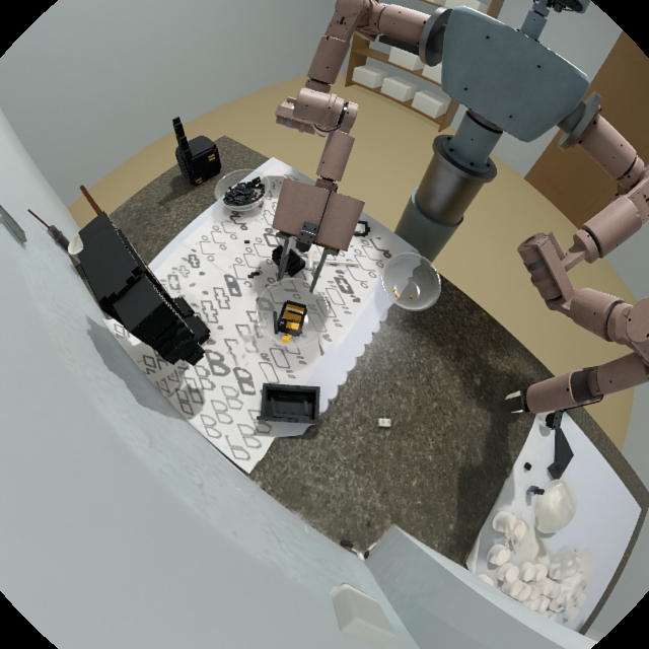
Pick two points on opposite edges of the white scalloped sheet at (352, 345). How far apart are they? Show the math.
Real size ≈ 6.3 cm
Endpoints: (339, 337), (363, 353)
Size in the image = √((363 − 339)² + (353 − 337)²) = 29 px
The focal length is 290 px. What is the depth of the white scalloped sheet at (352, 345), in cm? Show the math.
Depth = focal length × real size ÷ size in the image = 290 × 6.3 ÷ 29 = 63.0 cm
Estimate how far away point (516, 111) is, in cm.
35.7
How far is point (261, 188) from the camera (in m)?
0.723
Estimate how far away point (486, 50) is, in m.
0.295
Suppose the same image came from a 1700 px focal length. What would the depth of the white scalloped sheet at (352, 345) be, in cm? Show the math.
Depth = focal length × real size ÷ size in the image = 1700 × 6.3 ÷ 29 = 369.3 cm
